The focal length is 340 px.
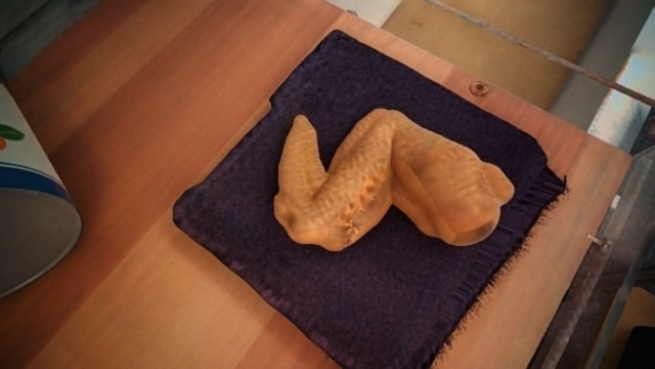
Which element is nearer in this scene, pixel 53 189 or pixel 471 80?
pixel 53 189

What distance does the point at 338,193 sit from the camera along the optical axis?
0.332ft

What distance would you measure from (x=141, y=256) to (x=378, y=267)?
8.8 cm

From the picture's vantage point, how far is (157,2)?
170mm

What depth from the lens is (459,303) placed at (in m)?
0.107

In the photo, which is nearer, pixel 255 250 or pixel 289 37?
pixel 255 250

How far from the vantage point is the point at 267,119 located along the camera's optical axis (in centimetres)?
12.9

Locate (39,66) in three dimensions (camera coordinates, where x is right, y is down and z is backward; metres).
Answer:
(-0.137, -0.056, -0.160)

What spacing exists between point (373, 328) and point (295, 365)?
0.031 m

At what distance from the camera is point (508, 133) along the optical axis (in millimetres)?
122

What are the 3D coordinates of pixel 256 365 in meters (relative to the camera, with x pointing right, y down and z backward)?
(-0.024, 0.060, -0.111)

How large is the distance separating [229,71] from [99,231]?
0.085 meters

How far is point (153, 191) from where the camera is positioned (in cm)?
13.4

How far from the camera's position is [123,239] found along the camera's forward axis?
128 millimetres

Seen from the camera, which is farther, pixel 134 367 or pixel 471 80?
pixel 471 80

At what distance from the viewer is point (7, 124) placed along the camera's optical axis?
10.6cm

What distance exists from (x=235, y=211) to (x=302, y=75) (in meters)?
0.061
